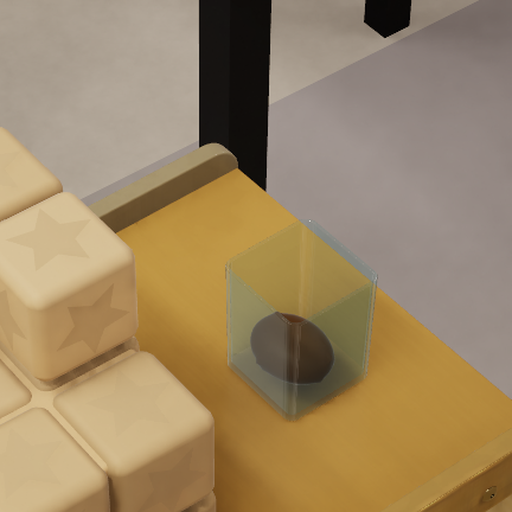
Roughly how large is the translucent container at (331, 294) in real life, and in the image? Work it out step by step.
Physical span ≈ 9.5 cm
Edge pixels: (257, 244), (345, 390)
Apparent span = √((345 − 257)² + (390 − 244)²) = 170 px
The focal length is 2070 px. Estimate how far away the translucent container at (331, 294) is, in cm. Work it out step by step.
Depth = focal length × physical span / apparent span = 2070 × 9.5 / 170 = 115.7 cm
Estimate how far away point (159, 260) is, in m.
1.199
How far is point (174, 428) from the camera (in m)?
0.952
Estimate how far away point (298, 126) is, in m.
2.780
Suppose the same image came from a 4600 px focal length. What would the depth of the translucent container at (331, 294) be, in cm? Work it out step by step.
Depth = focal length × physical span / apparent span = 4600 × 9.5 / 170 = 257.1 cm
